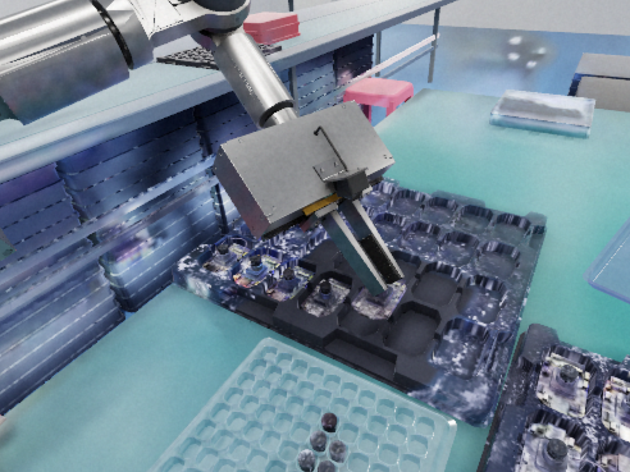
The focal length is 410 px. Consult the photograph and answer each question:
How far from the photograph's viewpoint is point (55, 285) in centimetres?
134.6

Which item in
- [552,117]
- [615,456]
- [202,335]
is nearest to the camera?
[615,456]

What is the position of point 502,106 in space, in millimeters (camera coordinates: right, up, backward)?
(452, 310, -966)

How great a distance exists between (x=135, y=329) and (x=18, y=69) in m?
0.288

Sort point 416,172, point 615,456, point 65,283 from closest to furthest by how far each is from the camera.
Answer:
1. point 615,456
2. point 416,172
3. point 65,283

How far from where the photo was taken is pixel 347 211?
0.414 metres

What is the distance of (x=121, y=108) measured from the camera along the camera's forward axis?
4.131 ft

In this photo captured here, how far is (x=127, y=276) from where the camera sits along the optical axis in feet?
5.181

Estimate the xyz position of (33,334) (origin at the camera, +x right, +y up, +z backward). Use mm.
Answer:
(-874, -308, -1328)

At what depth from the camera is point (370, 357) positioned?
1.385ft

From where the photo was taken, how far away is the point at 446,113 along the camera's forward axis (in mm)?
1024

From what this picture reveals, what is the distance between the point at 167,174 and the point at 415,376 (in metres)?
1.440

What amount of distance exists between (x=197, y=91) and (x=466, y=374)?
129.2cm

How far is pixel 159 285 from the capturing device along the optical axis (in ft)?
5.669

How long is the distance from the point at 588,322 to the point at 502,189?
0.307 meters

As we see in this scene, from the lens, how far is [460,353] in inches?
16.57

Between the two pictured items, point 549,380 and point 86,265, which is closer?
point 549,380

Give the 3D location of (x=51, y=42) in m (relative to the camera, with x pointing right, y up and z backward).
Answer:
(-0.194, 0.143, -0.314)

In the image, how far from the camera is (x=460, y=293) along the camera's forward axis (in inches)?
18.99

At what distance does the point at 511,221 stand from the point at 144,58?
0.521 m

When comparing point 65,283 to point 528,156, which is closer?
point 528,156

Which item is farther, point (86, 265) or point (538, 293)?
point (86, 265)

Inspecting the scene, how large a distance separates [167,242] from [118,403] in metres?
1.359
